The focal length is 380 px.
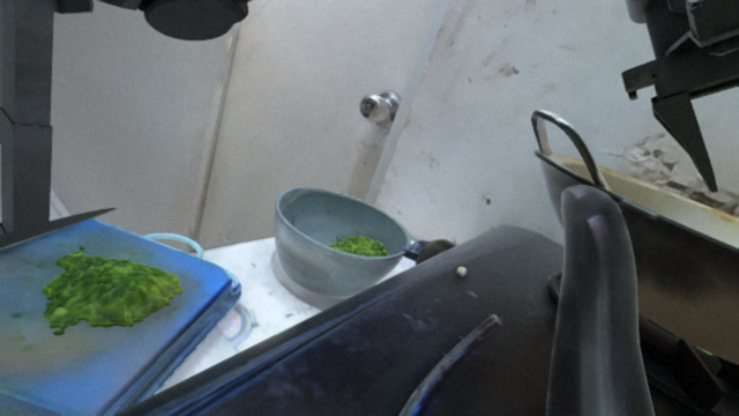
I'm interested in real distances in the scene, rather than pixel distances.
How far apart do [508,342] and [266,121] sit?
0.865 metres

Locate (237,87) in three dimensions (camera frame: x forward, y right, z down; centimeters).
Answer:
(102.7, -35.7, -32.6)

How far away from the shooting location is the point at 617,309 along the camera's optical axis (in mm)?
121

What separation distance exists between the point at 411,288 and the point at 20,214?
0.681 m

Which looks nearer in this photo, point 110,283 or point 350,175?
point 110,283

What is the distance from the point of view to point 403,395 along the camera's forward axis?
0.170 m

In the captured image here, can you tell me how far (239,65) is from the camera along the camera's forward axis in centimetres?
101.2

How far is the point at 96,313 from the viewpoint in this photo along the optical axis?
0.258 m

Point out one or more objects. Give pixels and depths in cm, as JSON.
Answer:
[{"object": "cutting board", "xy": [79, 365], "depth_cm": 22.5}, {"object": "knife", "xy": [35, 231], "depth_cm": 31.4}, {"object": "gray bowl", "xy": [312, 262], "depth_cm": 38.2}]

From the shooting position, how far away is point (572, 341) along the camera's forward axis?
113 millimetres

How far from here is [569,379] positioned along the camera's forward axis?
103mm

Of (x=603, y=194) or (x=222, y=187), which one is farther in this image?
(x=222, y=187)

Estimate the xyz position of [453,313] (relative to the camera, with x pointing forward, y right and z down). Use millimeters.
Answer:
(247, 54, 69)

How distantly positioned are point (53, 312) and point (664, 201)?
1.804 ft

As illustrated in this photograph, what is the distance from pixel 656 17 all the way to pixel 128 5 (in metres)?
0.571

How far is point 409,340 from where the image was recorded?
207 millimetres

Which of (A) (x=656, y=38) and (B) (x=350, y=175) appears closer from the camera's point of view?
(A) (x=656, y=38)

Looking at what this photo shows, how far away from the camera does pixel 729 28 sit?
199mm
